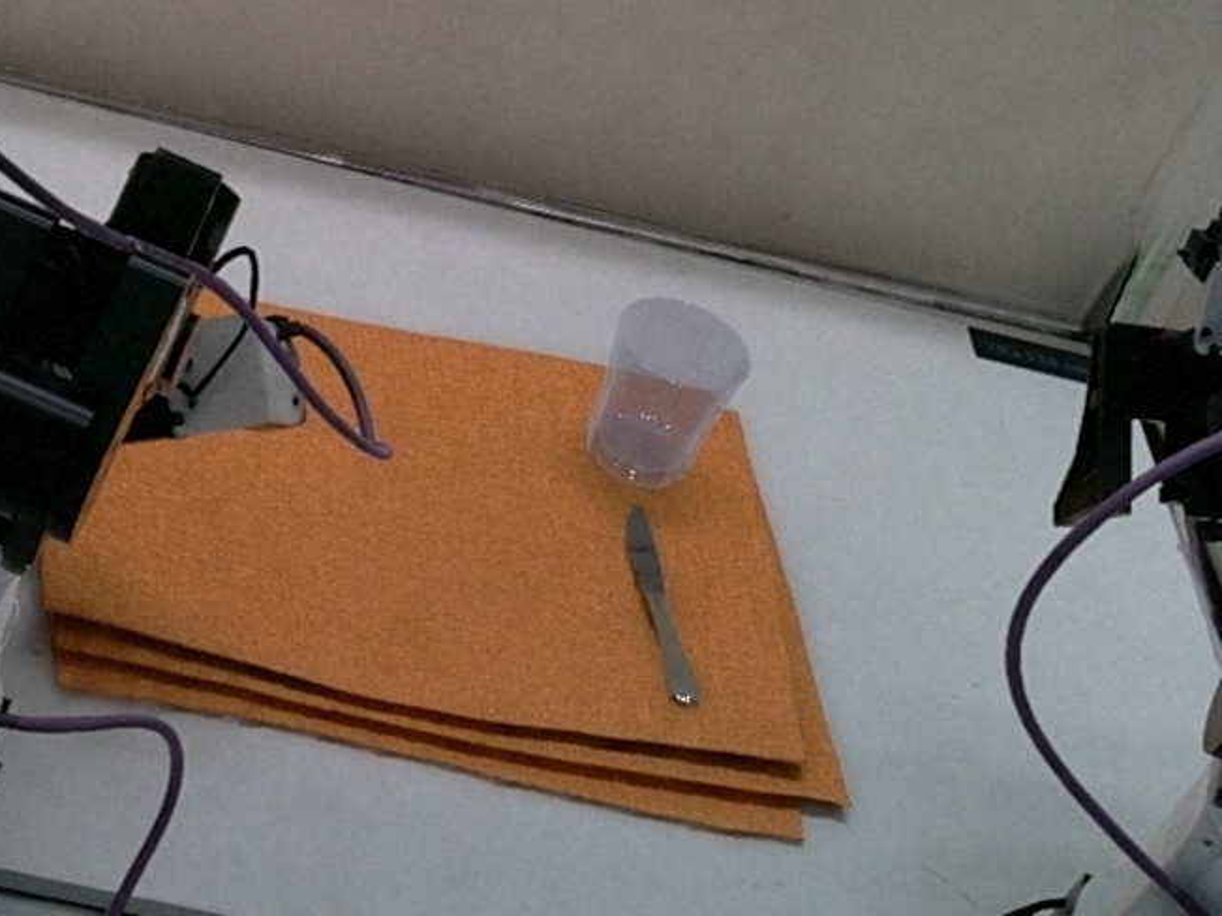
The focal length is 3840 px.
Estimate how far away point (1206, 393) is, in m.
2.006
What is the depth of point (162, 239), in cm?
185.4
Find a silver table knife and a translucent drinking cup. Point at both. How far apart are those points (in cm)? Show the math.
Silver table knife: pixel (678, 676), depth ≈ 215.3 cm
Translucent drinking cup: pixel (654, 361), depth ≈ 234.0 cm
Offset across the image ≈ 16.9 cm
Depth offset = 234.0 − 215.3 = 18.7 cm
Distance = √(offset across the image² + depth offset²) = √(16.9² + 18.7²) = 25.2 cm
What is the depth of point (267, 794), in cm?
200.5
